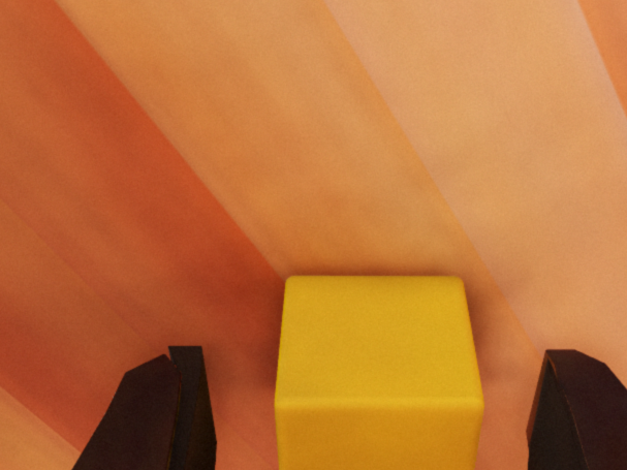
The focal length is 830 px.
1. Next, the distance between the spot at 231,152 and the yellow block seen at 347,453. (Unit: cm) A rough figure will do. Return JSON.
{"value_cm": 5}
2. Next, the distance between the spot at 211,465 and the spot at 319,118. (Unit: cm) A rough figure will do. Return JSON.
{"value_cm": 6}
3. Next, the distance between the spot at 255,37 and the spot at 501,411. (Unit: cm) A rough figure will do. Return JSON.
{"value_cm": 9}
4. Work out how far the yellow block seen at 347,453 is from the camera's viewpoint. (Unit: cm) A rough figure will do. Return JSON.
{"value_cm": 12}
